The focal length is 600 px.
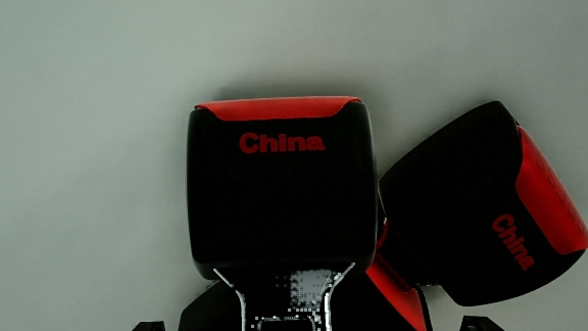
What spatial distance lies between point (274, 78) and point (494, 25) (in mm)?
64

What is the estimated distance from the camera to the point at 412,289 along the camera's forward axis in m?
0.203

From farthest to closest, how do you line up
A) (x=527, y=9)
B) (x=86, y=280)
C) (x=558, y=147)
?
(x=86, y=280), (x=558, y=147), (x=527, y=9)

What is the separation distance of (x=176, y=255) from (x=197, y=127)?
0.219 feet

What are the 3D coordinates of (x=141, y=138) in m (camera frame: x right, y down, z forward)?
(-0.046, -0.008, 0.183)

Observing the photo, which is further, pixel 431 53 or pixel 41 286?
pixel 41 286

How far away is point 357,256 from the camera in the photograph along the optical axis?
0.149m

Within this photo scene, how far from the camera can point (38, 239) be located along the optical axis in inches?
7.88

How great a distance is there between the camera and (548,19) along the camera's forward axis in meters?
0.169

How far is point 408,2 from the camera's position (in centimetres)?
16.5

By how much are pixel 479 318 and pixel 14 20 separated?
0.140 metres

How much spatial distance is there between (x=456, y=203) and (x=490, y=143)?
0.019 m

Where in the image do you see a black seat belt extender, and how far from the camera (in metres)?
(246, 197), 0.146 metres

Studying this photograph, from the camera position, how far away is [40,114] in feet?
0.585

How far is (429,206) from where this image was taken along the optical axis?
165 mm

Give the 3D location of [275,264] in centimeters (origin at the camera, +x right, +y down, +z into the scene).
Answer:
(-0.5, 2.5, 15.2)

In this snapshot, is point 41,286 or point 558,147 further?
point 41,286

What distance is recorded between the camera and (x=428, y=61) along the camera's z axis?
174 millimetres
